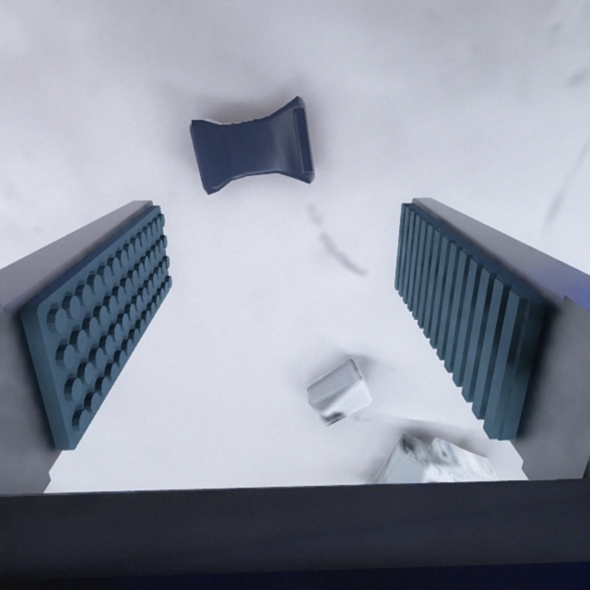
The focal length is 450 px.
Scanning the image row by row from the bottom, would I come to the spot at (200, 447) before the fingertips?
yes
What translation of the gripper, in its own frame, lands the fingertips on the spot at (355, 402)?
right: 1.0in, down: 2.6in and forward: 0.9in
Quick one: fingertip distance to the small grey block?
2.9in
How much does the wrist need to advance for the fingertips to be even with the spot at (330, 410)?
1.0in
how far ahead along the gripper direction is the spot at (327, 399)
0.9in
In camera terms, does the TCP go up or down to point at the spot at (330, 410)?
down
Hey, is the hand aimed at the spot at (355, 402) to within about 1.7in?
no
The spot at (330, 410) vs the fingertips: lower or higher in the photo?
lower
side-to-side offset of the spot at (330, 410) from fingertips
right: 0.7in
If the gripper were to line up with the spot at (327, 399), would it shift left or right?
right
